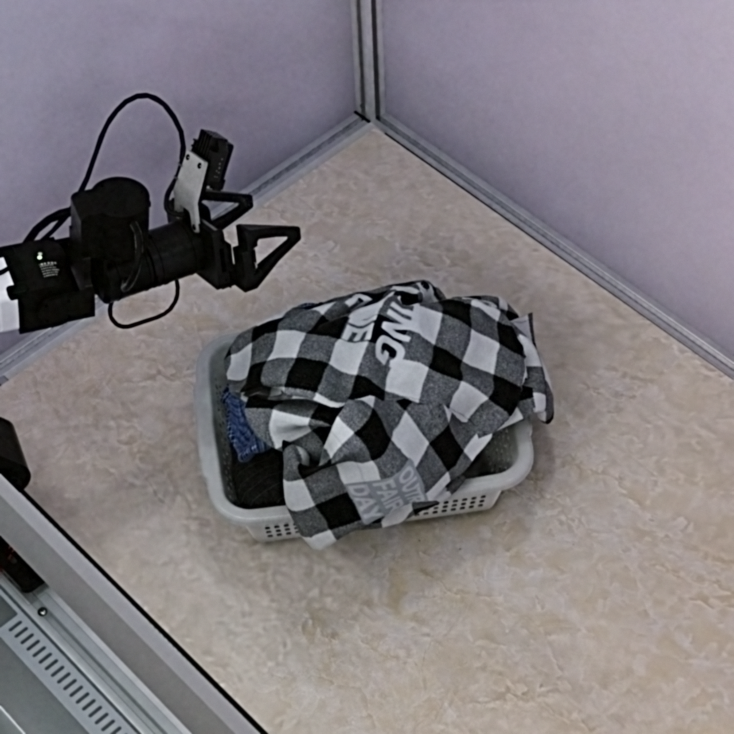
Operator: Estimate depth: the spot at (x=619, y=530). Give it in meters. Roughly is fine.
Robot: 1.8
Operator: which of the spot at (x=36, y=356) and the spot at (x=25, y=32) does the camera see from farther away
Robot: spot at (x=36, y=356)
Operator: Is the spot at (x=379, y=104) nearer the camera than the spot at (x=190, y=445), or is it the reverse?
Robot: spot at (x=190, y=445)
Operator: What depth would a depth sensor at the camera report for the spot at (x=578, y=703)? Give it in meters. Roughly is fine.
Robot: 1.7
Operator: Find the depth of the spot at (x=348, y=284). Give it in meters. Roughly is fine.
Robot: 2.1
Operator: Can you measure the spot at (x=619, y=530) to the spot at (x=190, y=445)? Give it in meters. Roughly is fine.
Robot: 0.5
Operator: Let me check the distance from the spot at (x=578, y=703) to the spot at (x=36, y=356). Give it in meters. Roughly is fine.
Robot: 0.8
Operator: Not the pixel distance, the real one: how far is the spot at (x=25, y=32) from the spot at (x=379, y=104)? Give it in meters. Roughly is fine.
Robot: 0.6
